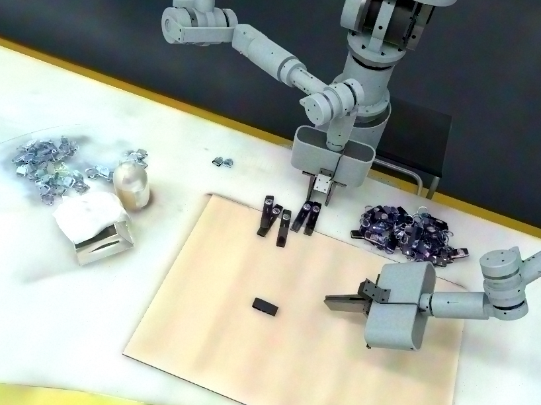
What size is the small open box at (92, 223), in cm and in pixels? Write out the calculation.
True size ≈ 12.0 cm
Opposite edges: (64, 233), (126, 211)
Size in pixels = sqrt((126 - 64)^2 + (233 - 211)^2) = 66 px
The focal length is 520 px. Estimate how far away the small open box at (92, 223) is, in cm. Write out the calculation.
Distance from the camera = focal length * true size / size in pixels = 520 * 12.0 / 66 = 94.5 cm
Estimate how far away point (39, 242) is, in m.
1.02
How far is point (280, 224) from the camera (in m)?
1.10
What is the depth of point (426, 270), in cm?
87.8
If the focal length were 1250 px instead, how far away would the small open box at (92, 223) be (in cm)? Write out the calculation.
Distance from the camera = focal length * true size / size in pixels = 1250 * 12.0 / 66 = 227.3 cm
